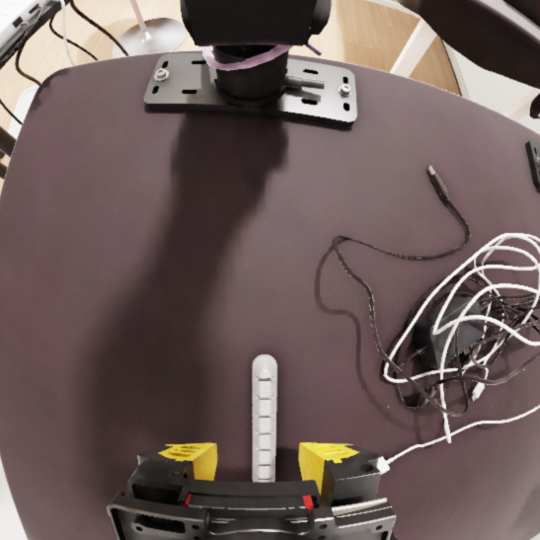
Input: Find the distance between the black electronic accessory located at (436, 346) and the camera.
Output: 20.0cm
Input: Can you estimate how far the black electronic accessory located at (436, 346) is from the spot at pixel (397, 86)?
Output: 26.1cm
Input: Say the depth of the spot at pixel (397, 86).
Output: 24.9cm
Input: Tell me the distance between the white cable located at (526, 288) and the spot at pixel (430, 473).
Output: 20.3cm
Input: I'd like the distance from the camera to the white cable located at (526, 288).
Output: 16.3cm
